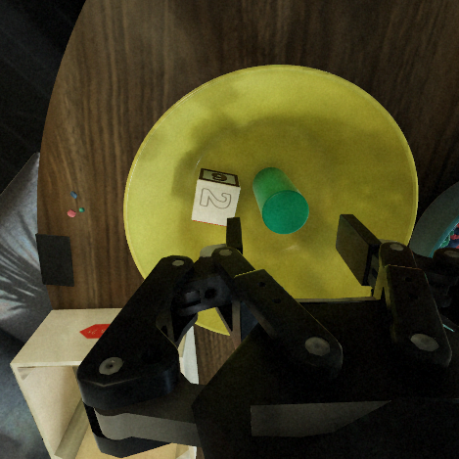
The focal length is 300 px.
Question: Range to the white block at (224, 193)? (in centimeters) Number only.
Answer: 20.6

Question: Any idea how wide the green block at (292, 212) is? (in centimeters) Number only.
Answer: 2.8

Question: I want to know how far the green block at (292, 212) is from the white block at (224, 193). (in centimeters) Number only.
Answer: 5.0

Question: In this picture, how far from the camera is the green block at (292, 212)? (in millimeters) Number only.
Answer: 181

